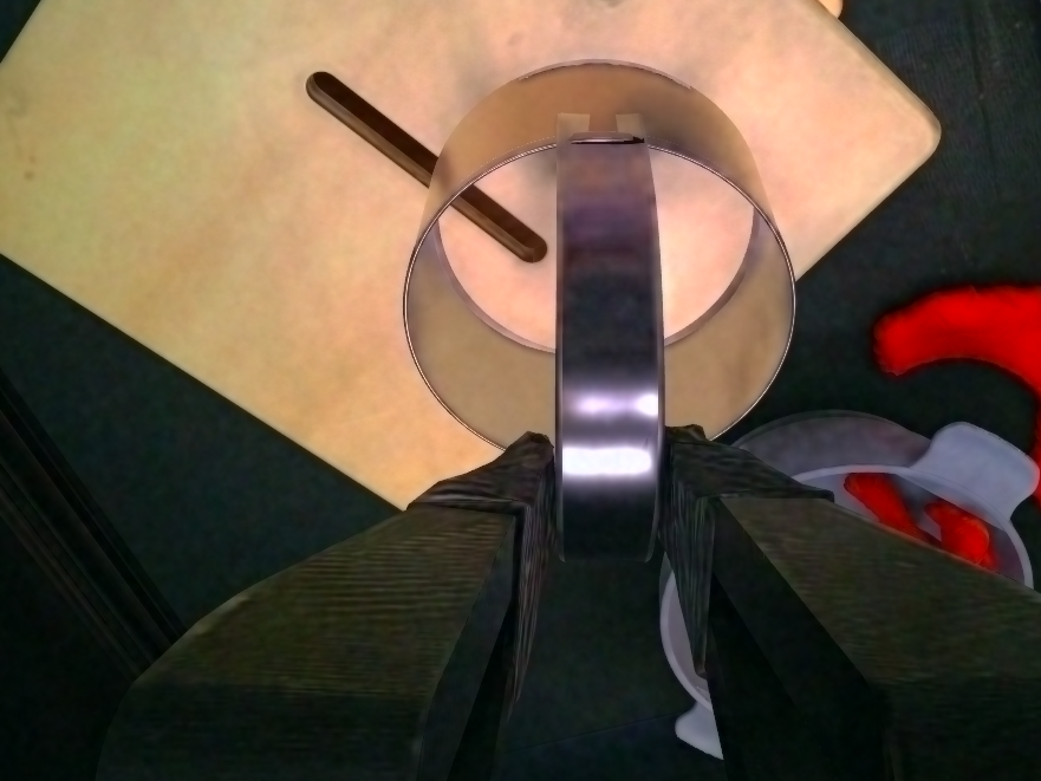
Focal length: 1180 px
- the round cutter width across: 5.8 centimetres
